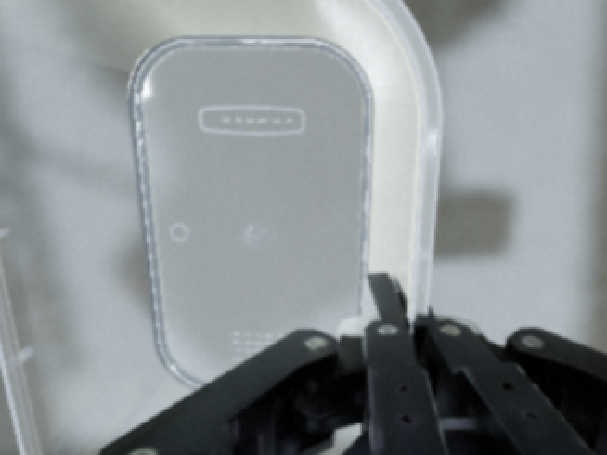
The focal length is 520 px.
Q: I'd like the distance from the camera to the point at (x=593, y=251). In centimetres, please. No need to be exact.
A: Somewhere near 21 centimetres.
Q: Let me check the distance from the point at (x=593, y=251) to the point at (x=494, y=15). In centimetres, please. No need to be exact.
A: I get 10 centimetres.
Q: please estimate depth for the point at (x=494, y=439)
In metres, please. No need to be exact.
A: Estimated at 0.09 metres.
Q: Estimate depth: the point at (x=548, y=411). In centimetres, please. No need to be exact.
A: It's about 9 centimetres away.
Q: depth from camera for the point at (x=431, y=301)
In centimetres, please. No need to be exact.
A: Close to 22 centimetres.
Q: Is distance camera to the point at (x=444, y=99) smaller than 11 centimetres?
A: no
